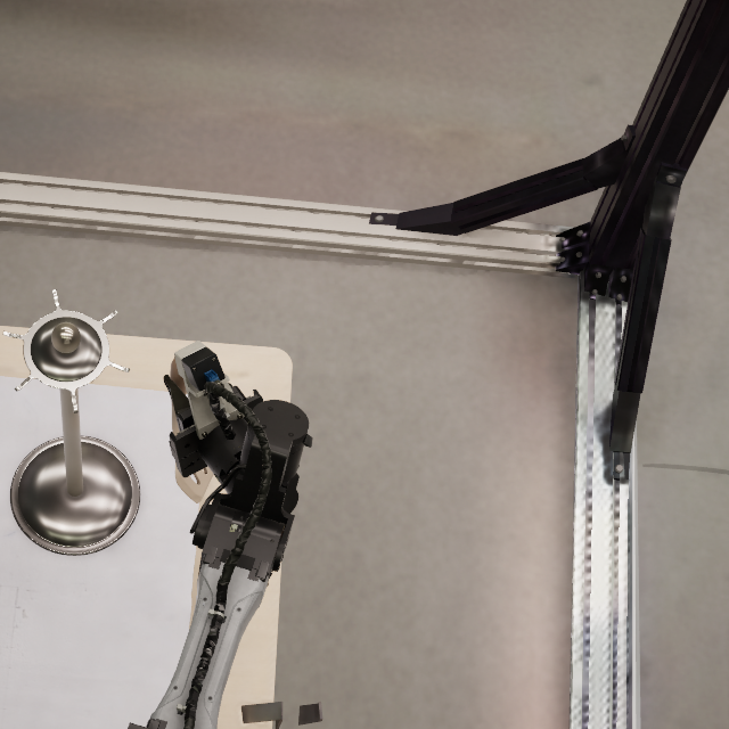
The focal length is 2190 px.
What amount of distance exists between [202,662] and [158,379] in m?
0.72

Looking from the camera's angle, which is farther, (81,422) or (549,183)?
(549,183)

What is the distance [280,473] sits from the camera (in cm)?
206.7

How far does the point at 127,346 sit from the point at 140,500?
21.1 cm

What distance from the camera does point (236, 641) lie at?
6.622 feet

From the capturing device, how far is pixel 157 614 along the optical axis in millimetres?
2500

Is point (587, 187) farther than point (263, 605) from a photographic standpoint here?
Yes

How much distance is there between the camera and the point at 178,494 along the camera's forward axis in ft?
8.42

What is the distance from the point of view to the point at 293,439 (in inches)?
81.41

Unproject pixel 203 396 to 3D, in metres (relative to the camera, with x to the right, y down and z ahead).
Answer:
(-0.158, 0.032, 2.148)

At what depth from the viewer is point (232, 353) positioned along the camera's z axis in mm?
2675

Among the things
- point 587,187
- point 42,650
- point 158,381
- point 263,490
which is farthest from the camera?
point 587,187

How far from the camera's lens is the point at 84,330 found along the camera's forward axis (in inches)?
86.75

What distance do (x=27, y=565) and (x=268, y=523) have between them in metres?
0.53

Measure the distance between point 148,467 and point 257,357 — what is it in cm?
20.6

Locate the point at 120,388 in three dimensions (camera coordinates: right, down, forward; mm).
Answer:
(-292, 29, 2617)

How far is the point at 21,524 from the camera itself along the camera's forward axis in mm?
2525
